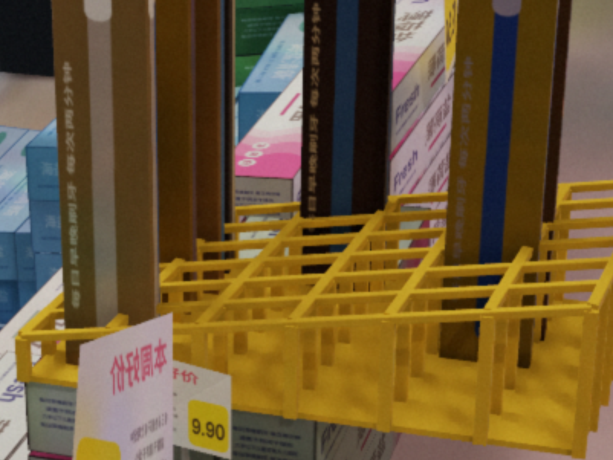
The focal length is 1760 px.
The camera is separated from point (522, 90) by 771 mm.
The camera is separated from the yellow toothbrush rack near (266, 353) by 835 mm.
The camera is separated from point (389, 257) by 823 mm.
The camera is separated from point (416, 159) by 1036 mm.
The camera is separated from point (398, 366) by 790 mm.
The camera is separated from point (398, 23) by 1071 mm.
The z-distance from the camera to point (297, 234) is 881 mm.
The camera is separated from point (6, 292) by 1453 mm.
